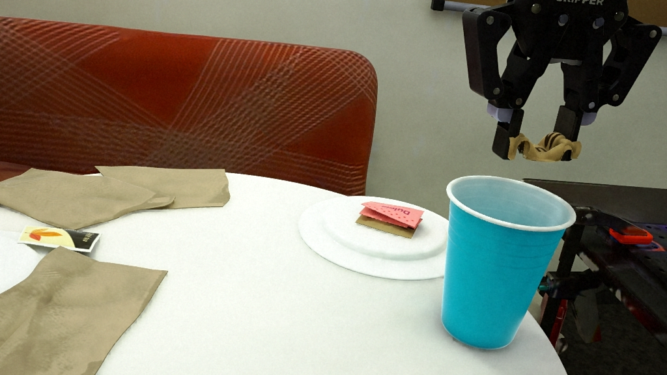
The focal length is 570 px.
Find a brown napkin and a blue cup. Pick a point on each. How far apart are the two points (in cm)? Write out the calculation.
Brown napkin: at (96, 207), depth ≈ 58.6 cm
Blue cup: at (512, 237), depth ≈ 39.8 cm
Difference in the image plane ≈ 37.1 cm
Depth difference = 58.6 - 39.8 = 18.8 cm
Distance = √(difference in the image plane² + depth difference²) = √(37.1² + 18.8²) = 41.6 cm
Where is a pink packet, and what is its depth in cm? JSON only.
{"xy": [393, 210], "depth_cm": 60.6}
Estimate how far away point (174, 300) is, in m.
0.464
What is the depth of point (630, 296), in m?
0.568
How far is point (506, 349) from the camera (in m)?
0.457
